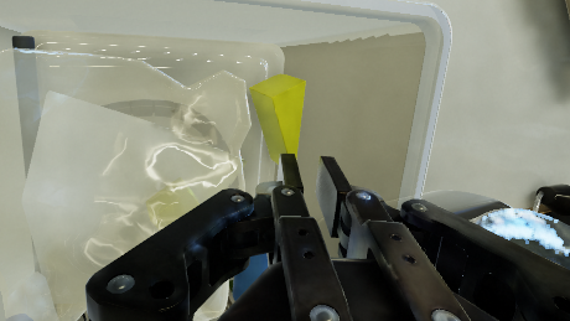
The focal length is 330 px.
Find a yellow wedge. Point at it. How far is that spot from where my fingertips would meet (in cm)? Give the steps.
Where the fingertips would meet: pixel (305, 174), depth ~ 16.9 cm
Yellow wedge: pixel (279, 112), depth ~ 20.2 cm
Forward = object depth - fingertip depth = 20.2 - 16.9 = 3.3 cm
Right of the fingertips ~ -1.0 cm
Down from the fingertips ~ -3.1 cm
Distance = sqrt(forward**2 + right**2 + down**2) = sqrt(3.3**2 + (-1.0)**2 + (-3.1)**2) = 4.6 cm
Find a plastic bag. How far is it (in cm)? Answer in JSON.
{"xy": [41, 193], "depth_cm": 16.0}
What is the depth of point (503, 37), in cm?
31.6
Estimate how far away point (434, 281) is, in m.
0.078
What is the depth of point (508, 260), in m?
0.093
